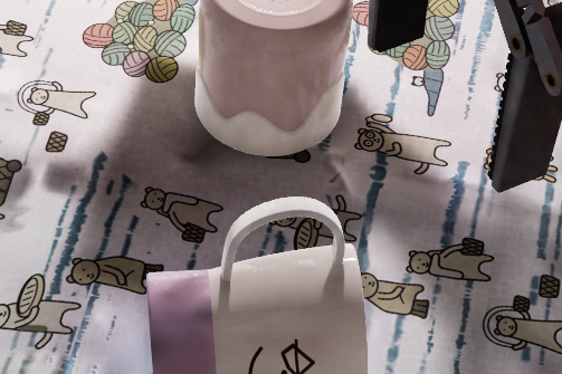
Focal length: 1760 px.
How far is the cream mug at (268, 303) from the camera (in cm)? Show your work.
True size ~ 10.2 cm
Opposite edges: (148, 310), (364, 299)
Apparent size = sqrt((364 - 148)**2 + (310 - 299)**2) = 216 px
Depth = focal length * true size / apparent size = 1760 * 10.2 / 216 = 83.1 cm
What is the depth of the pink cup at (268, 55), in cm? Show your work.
True size ~ 8.0 cm
Opposite edges: (199, 52), (345, 60)
Apparent size = sqrt((345 - 199)**2 + (60 - 52)**2) = 146 px
Depth = focal length * true size / apparent size = 1760 * 8.0 / 146 = 96.4 cm
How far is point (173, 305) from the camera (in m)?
0.84
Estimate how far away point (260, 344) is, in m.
0.83
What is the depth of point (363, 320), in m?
0.83
